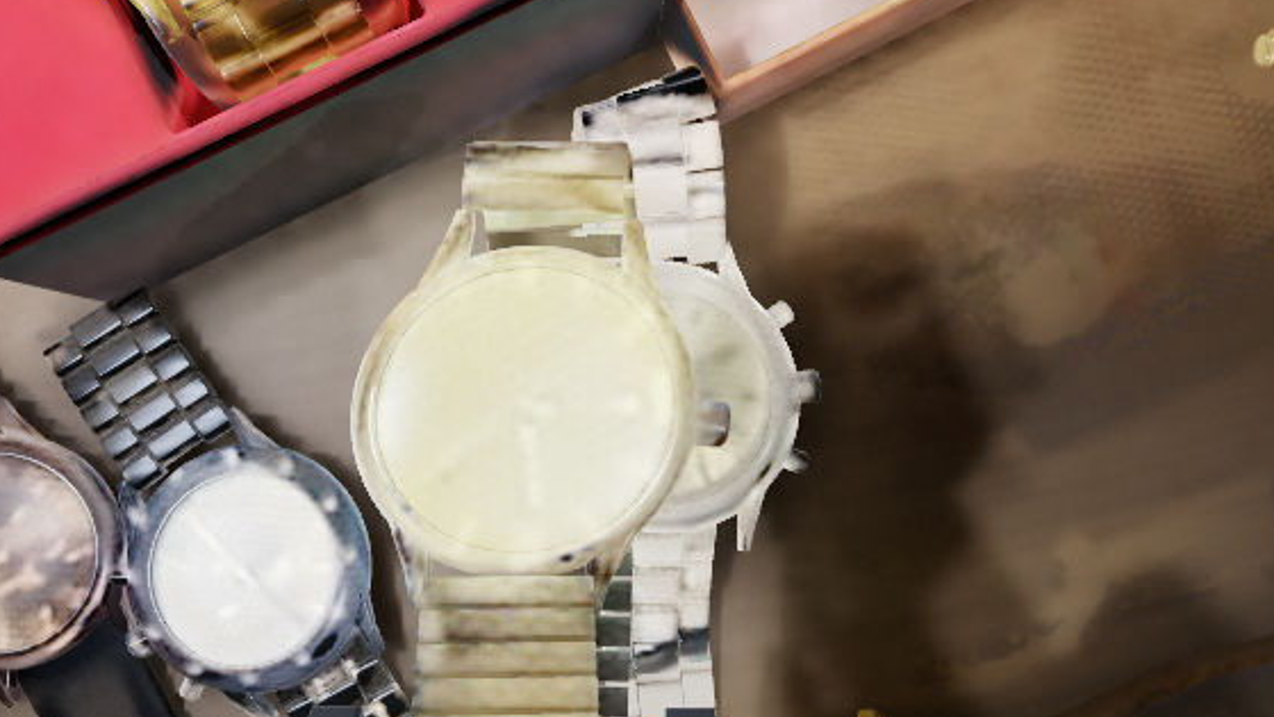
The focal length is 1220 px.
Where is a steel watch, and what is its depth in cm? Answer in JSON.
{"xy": [265, 608], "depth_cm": 19.7}
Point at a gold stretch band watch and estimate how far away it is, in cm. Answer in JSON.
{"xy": [560, 470], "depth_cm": 12.4}
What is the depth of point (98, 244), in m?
0.175
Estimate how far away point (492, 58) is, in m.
0.176
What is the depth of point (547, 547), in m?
0.124
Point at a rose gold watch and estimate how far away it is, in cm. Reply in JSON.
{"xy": [12, 599], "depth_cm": 19.9}
